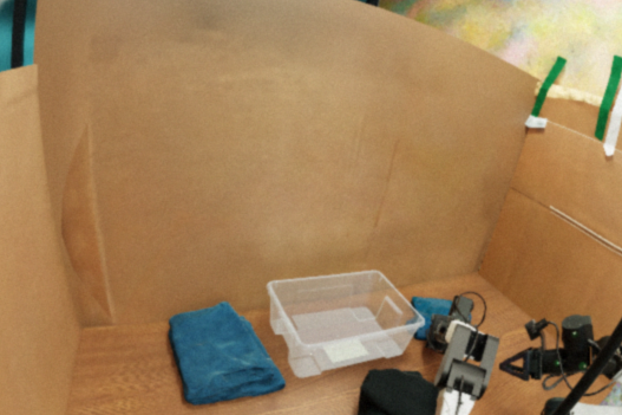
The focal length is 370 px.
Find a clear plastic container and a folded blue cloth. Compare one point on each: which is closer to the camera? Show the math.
Clear plastic container: at (349, 324), depth ≈ 111.8 cm
Folded blue cloth: at (227, 343), depth ≈ 91.2 cm
Depths: 91.2 < 111.8
Closer to the camera: folded blue cloth
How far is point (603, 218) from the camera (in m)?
0.983
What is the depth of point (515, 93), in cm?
113.5
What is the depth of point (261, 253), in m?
1.030
